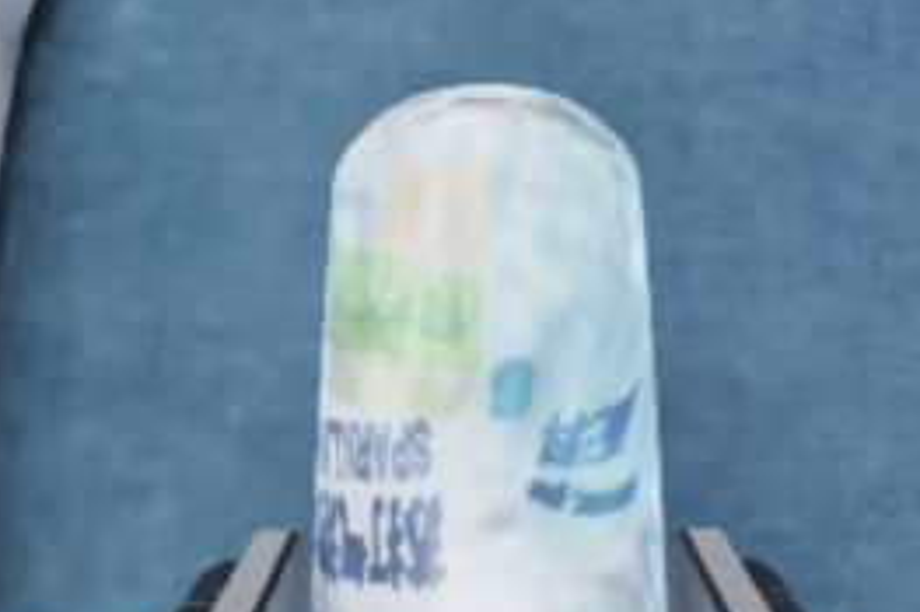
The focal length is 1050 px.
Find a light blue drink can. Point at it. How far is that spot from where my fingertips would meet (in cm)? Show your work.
Where the fingertips would meet: at (489, 599), depth ≈ 15.3 cm
Light blue drink can: at (449, 540), depth ≈ 13.7 cm
Forward = object depth - fingertip depth = 13.7 - 15.3 = -1.6 cm
Right of the fingertips ≈ -0.5 cm
Down from the fingertips ≈ -1.1 cm
Total distance = √(forward² + right² + down²) = √((-1.6)² + (-0.5)² + (-1.1)²) = 2.0 cm
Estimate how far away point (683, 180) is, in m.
0.28
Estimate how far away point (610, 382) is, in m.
0.15
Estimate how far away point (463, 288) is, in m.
0.15
